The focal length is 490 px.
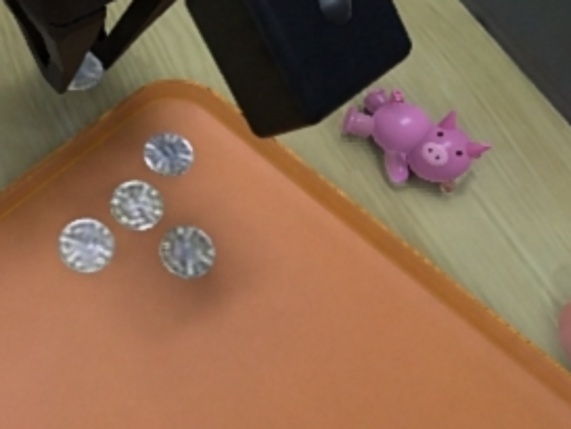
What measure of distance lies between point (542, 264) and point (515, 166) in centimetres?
5.9

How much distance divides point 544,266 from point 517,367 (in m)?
0.06

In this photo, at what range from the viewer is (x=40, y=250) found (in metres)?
0.19

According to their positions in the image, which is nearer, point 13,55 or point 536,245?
point 13,55

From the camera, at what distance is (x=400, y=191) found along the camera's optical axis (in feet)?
0.94

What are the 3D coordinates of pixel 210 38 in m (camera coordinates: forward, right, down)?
(0.115, -0.019, -0.042)

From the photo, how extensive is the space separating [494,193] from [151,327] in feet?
0.67

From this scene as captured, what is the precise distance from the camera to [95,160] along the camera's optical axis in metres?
0.22

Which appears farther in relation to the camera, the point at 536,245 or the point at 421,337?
the point at 536,245

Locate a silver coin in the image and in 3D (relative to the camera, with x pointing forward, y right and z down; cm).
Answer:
(78, 254), at (19.5, -9.1, 1.8)

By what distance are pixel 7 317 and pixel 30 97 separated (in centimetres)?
11.6

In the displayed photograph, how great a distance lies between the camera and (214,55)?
0.12 meters

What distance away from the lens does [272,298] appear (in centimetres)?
22.7

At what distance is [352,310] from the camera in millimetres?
240

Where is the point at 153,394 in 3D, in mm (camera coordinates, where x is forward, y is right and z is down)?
(187, -54, 71)

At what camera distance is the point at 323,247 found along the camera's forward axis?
0.25m

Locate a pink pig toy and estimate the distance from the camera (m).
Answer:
[442,151], 0.272 m

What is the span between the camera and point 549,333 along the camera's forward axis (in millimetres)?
281
